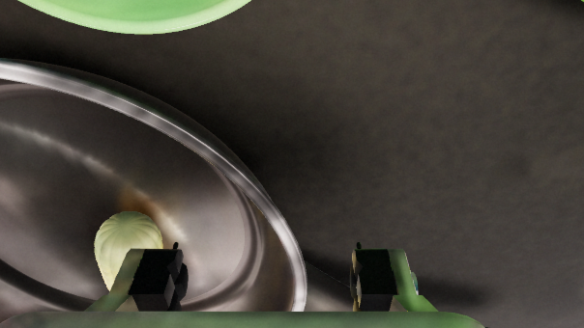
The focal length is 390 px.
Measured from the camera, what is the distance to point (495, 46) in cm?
15.2

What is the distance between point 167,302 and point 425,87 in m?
0.13

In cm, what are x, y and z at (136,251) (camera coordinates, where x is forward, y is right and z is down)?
(11.2, -4.5, 2.5)

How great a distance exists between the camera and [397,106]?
0.559 feet

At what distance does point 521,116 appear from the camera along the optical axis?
17.1cm

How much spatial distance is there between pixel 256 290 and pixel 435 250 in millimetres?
113

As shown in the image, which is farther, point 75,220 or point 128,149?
point 75,220

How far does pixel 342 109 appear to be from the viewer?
0.566 ft

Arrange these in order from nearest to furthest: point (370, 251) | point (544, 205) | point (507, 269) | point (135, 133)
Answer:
point (370, 251)
point (135, 133)
point (544, 205)
point (507, 269)

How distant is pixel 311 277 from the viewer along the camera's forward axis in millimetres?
212

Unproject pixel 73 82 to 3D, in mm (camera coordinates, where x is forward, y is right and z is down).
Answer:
(123, -69, -26)

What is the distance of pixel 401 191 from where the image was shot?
202 mm

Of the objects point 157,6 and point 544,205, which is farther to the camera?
point 544,205

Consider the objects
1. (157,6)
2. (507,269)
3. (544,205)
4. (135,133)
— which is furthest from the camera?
(507,269)

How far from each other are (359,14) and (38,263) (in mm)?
245

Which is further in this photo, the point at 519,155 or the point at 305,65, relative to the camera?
the point at 519,155

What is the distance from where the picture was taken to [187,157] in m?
0.19

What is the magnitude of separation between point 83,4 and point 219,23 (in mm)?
85

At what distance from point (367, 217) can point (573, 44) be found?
0.12m

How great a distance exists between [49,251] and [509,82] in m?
0.27

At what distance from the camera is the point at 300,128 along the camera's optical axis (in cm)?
18.0

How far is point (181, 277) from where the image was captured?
0.385 ft

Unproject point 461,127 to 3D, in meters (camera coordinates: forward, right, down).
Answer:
(0.176, 0.078, -0.017)
